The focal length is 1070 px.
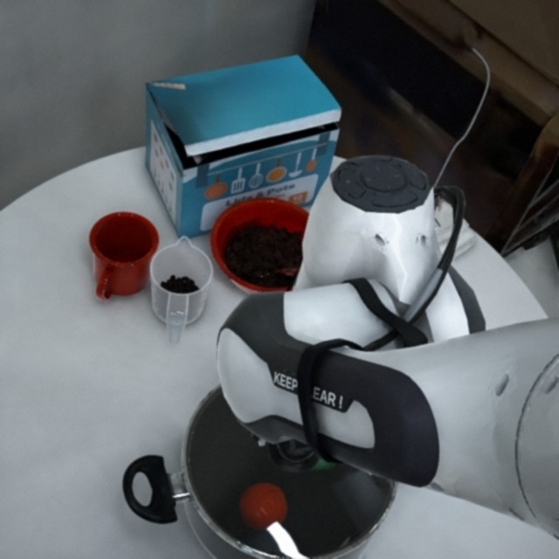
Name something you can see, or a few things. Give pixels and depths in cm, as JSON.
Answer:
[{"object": "black pot", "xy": [154, 472], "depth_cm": 118.5}, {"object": "blue cardboard box", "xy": [203, 140], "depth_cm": 137.2}, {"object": "red mug", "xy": [117, 238], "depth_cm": 147.1}, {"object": "red bowl", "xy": [249, 210], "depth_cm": 151.4}, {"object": "clear measuring cup", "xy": [182, 259], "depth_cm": 143.5}]

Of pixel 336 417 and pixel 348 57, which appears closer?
pixel 336 417

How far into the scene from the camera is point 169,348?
1.417 m

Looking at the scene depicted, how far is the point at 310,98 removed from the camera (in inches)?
57.12

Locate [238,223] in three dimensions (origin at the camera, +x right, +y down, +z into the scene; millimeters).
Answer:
(-58, -80, 1514)

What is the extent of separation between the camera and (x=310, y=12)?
221.5 centimetres

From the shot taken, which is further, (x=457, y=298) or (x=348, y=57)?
(x=348, y=57)

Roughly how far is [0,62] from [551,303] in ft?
3.153

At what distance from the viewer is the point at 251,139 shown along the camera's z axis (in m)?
1.399

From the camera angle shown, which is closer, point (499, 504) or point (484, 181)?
point (499, 504)

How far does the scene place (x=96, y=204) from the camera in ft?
5.051

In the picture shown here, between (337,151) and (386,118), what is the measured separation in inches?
7.74

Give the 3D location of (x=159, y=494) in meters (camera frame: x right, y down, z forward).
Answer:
(-0.131, 0.236, 1.168)

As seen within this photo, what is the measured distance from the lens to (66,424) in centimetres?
133.3

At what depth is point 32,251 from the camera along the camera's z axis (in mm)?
1477

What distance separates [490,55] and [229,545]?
1.028m

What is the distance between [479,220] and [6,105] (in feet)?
2.916

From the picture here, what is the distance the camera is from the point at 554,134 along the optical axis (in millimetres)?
1694
